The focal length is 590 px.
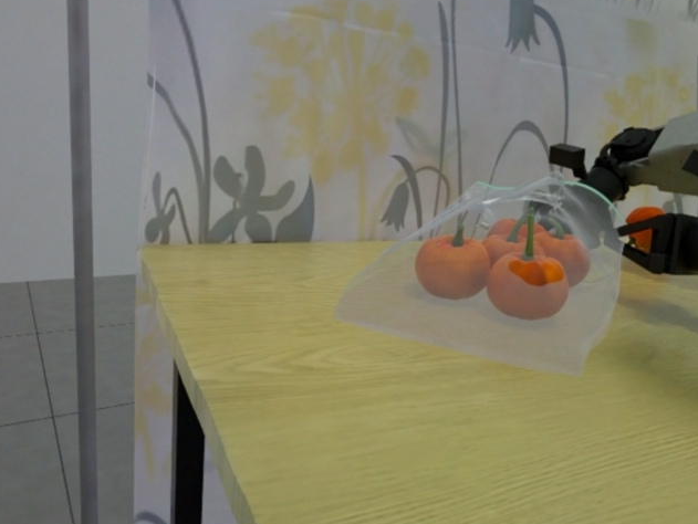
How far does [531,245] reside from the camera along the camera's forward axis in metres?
0.605

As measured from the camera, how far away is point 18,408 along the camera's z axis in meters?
1.686

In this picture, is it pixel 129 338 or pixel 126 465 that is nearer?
pixel 126 465

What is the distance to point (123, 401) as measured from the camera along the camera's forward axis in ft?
5.802

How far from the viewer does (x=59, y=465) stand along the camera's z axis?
146.4 cm

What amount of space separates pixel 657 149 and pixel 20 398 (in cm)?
174.8

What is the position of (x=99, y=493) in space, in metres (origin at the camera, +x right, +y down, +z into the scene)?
(-0.575, 0.534, 1.383)

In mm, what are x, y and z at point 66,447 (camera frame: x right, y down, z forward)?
(-721, 474, 1538)

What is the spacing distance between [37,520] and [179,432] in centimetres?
77.9

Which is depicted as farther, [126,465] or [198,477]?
[126,465]

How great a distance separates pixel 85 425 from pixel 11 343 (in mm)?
1492

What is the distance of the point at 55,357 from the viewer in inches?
78.42

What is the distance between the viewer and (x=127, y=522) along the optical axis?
130.4 centimetres

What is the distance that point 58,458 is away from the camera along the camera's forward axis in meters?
1.492

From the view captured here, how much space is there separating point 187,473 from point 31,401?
1.188 meters

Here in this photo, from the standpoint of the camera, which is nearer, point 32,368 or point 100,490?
point 100,490

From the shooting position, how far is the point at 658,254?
0.627 meters

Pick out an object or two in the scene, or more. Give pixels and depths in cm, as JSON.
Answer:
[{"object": "orange pumpkin", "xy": [528, 274], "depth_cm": 57.6}]
